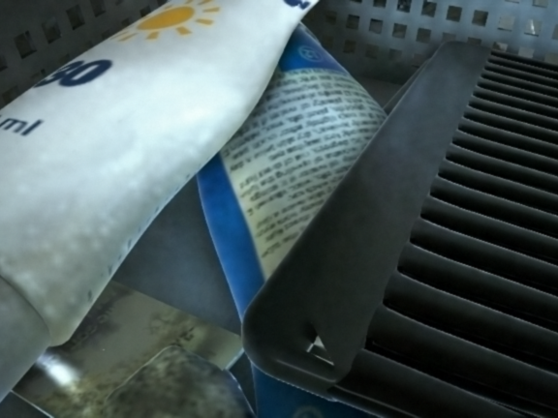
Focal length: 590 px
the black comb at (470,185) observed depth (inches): 4.3
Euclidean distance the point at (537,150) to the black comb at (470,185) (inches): 1.1
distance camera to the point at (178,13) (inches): 5.4
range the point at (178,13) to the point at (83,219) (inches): 2.4
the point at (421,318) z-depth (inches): 3.1
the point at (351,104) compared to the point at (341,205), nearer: point at (341,205)
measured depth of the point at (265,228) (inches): 4.7
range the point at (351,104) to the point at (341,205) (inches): 2.0
